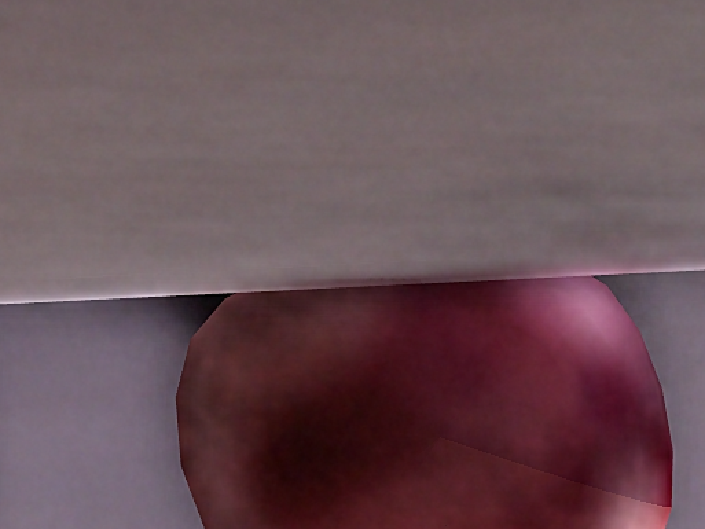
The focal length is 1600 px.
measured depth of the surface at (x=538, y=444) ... 10 cm
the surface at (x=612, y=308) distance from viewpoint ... 11 cm
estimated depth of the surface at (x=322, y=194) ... 9 cm
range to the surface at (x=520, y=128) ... 9 cm
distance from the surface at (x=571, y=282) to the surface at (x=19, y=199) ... 4 cm
